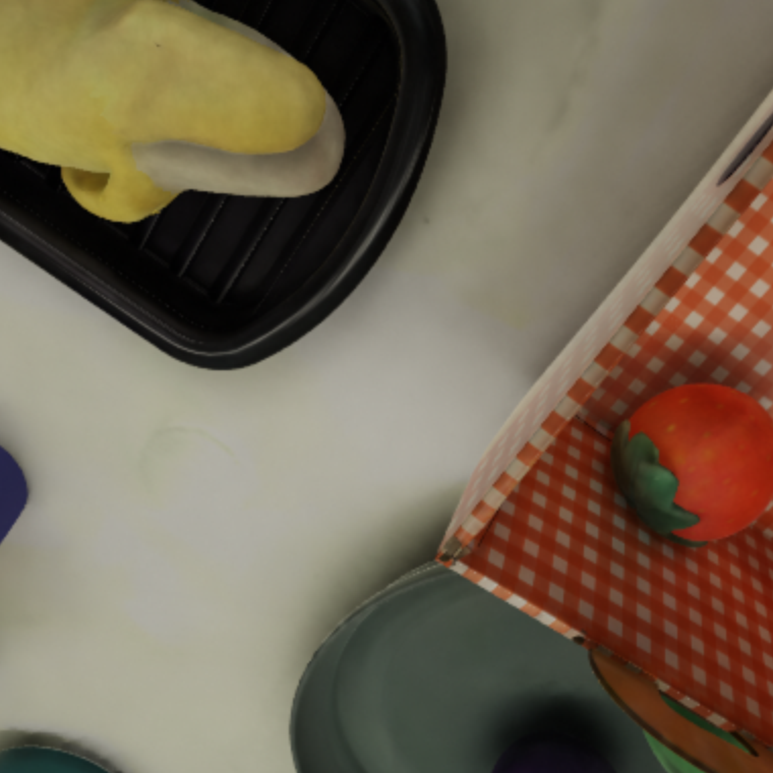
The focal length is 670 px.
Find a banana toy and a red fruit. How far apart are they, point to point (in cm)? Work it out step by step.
Banana toy: at (210, 82), depth ≈ 16.6 cm
Red fruit: at (735, 450), depth ≈ 20.8 cm
Offset across the image ≈ 17.7 cm
Depth offset = 20.8 - 16.6 = 4.2 cm
Total distance = √(offset across the image² + depth offset²) = √(17.7² + 4.2²) = 18.2 cm
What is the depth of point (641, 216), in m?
0.232
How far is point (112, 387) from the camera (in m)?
0.286
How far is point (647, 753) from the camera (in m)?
0.339
